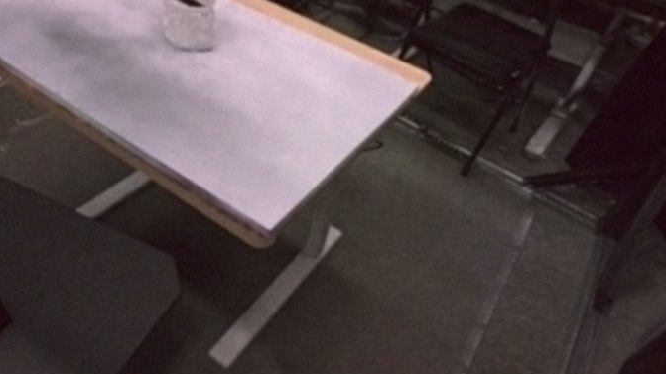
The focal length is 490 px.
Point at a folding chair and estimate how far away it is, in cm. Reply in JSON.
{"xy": [463, 49], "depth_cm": 160.8}
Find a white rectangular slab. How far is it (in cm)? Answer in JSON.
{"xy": [259, 161], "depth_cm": 75.3}
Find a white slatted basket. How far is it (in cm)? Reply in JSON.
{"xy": [202, 39], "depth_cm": 99.4}
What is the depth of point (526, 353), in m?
1.279
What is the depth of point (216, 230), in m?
1.434
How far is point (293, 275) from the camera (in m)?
1.331
